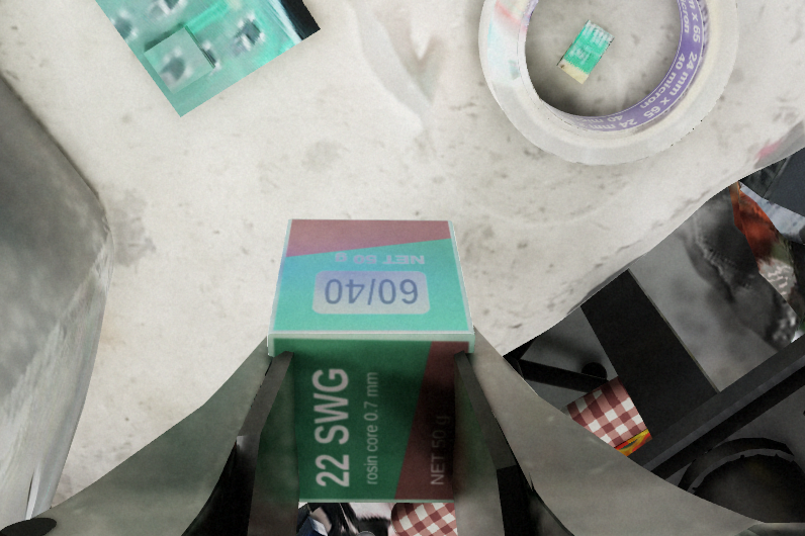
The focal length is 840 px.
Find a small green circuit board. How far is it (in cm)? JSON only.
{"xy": [591, 51], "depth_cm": 35.8}
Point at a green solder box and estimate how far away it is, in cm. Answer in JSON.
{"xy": [355, 388], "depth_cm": 12.7}
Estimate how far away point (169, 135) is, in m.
0.361
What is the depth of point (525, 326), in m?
0.404
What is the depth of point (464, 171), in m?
0.375
